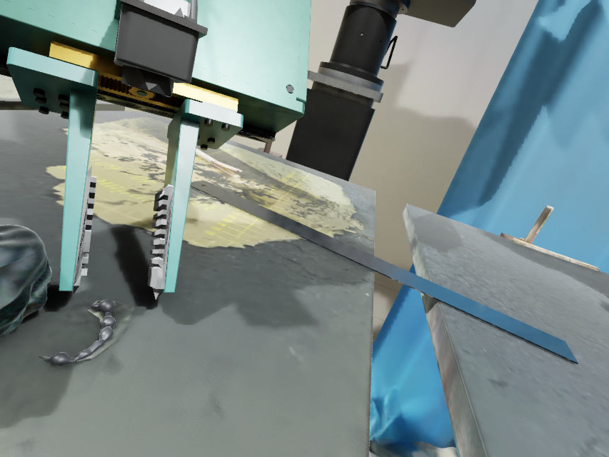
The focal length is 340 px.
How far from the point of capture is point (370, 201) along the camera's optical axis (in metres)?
0.46

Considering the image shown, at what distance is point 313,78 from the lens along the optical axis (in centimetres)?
64.4

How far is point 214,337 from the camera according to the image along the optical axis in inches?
5.74

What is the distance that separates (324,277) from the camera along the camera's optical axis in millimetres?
227

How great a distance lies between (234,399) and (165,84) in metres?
0.11

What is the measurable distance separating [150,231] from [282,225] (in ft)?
0.35

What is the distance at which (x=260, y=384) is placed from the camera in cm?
13.2

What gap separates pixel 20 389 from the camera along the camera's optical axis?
99 millimetres

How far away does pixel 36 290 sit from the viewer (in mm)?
116

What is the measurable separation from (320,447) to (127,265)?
4.90 inches

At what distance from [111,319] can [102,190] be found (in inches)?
5.73

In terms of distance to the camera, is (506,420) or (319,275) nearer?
(506,420)

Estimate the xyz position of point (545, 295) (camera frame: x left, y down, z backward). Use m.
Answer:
(-0.222, 0.062, -0.331)

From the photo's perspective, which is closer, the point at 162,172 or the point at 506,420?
the point at 506,420

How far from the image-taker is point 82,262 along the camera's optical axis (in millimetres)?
122

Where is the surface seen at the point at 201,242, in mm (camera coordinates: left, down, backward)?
(67, 9, -217)

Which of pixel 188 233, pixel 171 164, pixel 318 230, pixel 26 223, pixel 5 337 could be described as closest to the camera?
pixel 5 337
